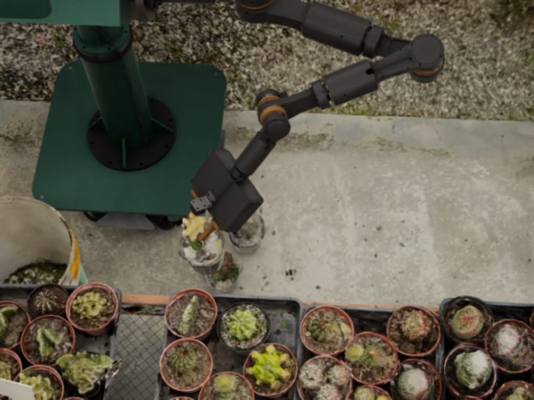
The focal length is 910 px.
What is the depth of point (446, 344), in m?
1.752
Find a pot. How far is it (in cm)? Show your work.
Position in the image: (182, 354)
Edges: (173, 389), (198, 340)
Size in pixels = sqrt((198 - 173)**2 + (389 - 340)**2) = 55 px
True size ~ 10.2 cm
Distance = focal length * true size / size in pixels = 910 * 10.2 / 55 = 168.8 cm
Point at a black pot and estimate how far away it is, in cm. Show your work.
Position in the image: (252, 330)
Edges: (220, 314), (266, 339)
Size in pixels = sqrt((266 - 220)**2 + (339 - 314)**2) = 52 px
True size ~ 10.0 cm
Distance = focal length * true size / size in pixels = 910 * 10.0 / 52 = 175.0 cm
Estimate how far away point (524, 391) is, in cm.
163.0
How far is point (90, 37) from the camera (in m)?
2.106
